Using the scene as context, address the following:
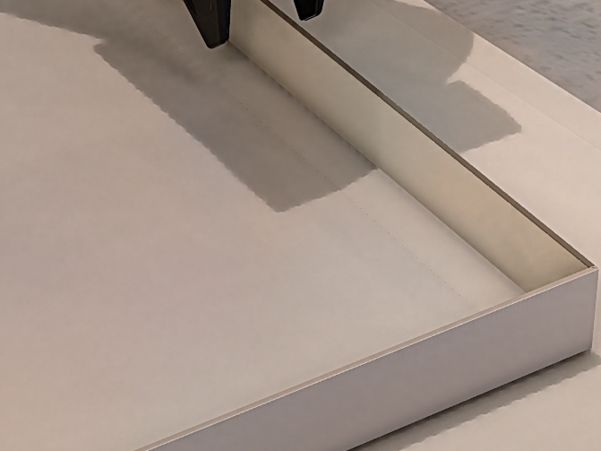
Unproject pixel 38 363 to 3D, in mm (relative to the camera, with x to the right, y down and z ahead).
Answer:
(-77, 40, 750)

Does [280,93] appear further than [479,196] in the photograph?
Yes

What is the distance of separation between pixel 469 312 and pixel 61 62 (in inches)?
7.69

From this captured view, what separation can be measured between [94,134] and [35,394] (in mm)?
137

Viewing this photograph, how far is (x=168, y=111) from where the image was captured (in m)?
0.862

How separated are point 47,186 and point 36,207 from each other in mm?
12

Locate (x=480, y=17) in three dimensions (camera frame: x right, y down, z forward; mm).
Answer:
(66, -76, 932)

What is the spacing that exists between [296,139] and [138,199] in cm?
6.1

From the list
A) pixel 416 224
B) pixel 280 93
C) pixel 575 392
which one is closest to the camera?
pixel 575 392

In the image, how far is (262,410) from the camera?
0.692 m

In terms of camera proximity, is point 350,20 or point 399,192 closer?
point 399,192

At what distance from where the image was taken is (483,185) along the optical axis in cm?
77.9

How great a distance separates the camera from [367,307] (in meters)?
0.774

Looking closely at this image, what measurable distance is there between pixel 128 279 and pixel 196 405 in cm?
6.5

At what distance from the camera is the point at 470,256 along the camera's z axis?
0.791m

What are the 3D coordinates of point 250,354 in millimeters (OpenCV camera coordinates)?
(-15, 38, 754)

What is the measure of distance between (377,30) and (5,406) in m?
0.242

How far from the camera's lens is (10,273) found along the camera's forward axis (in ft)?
2.581

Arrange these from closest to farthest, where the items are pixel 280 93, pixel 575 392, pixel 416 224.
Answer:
pixel 575 392 < pixel 416 224 < pixel 280 93

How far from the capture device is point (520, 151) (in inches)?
33.40

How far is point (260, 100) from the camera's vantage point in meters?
0.866

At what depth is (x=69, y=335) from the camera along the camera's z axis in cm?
76.1
